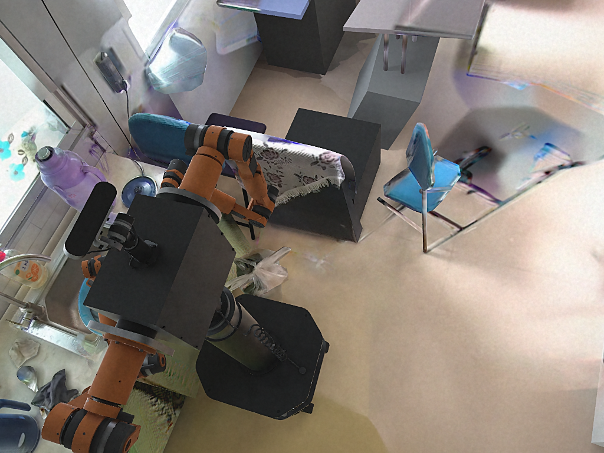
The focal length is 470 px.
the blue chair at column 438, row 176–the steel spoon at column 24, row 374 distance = 1.89 metres
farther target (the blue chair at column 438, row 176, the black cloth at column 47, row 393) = the blue chair
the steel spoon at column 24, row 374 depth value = 1.69 metres
